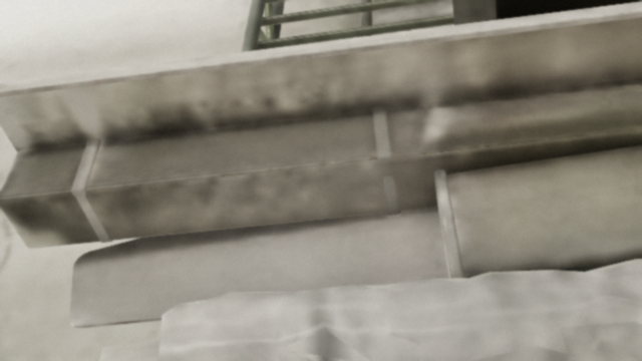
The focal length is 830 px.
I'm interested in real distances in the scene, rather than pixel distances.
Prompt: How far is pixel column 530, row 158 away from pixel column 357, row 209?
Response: Around 4.6 cm.

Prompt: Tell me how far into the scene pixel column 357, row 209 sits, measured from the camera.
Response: Around 21.9 cm.

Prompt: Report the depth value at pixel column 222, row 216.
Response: Around 22.1 cm.

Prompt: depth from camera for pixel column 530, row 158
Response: Around 20.6 cm.

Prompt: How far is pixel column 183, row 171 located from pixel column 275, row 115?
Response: Around 2.9 cm.

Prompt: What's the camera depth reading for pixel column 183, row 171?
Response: Around 21.4 cm.

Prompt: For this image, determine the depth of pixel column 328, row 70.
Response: Around 21.2 cm.

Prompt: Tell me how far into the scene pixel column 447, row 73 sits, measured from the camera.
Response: Around 21.3 cm.

